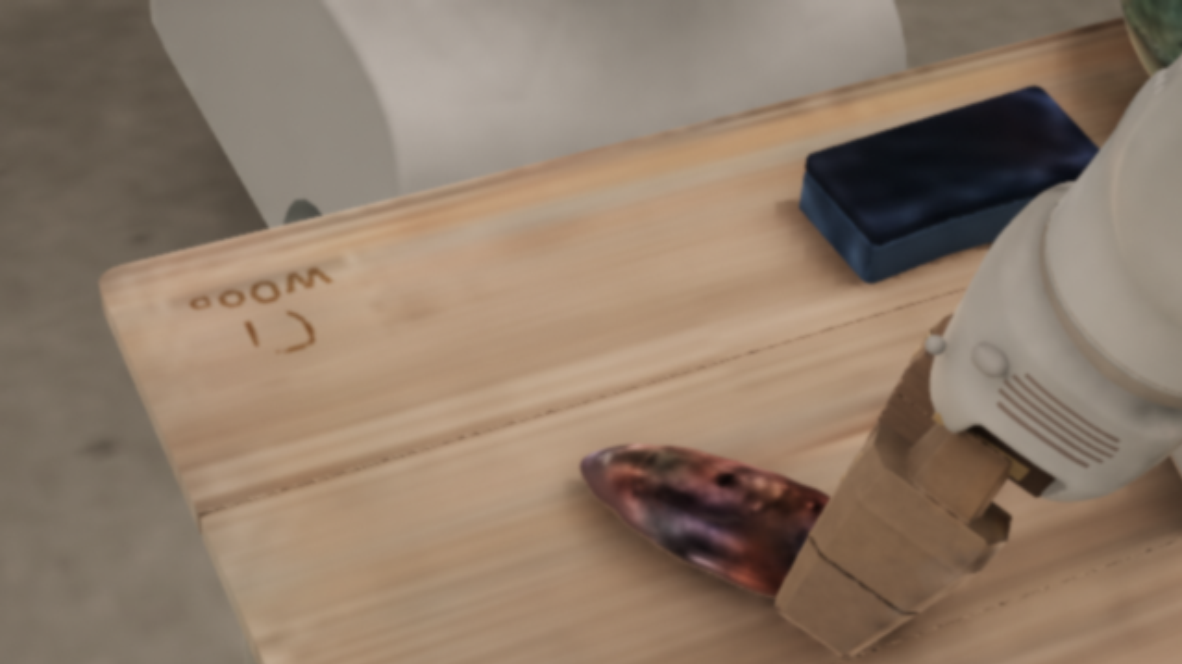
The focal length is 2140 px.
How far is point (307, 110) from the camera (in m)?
1.330
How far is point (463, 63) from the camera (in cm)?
124.0
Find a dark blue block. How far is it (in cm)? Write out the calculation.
Location: (927, 174)
Edge pixels: (815, 227), (1087, 136)
Span in the image = √((1087 - 815)² + (227 - 136)²) = 287 px
Physical span ≈ 12.9 cm
Distance from the camera = focal length · physical span / span in the image = 2140 · 12.9 / 287 = 96.2 cm
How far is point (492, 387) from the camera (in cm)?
85.3
